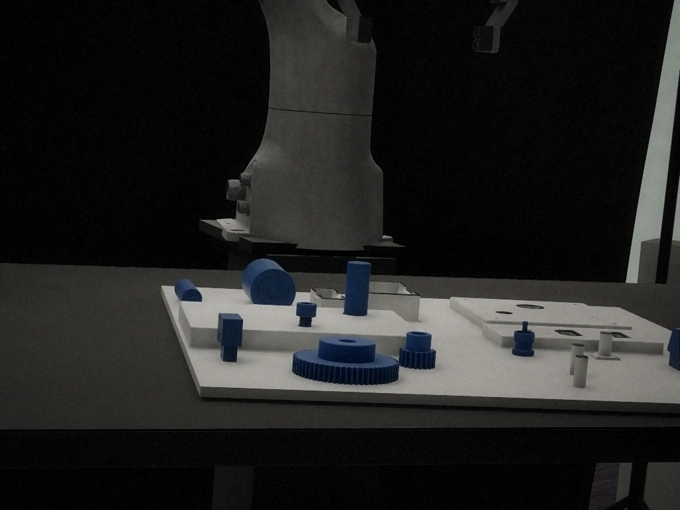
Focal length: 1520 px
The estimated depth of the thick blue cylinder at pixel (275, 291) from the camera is 109.9 centimetres.
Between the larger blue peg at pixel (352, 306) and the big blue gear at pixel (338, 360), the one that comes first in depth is the big blue gear.
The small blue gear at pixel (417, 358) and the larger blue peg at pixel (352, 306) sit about 11.4 centimetres from each other.
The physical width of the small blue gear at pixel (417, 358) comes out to 2.3 centimetres.
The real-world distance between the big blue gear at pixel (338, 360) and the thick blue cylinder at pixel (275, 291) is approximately 22.9 centimetres.
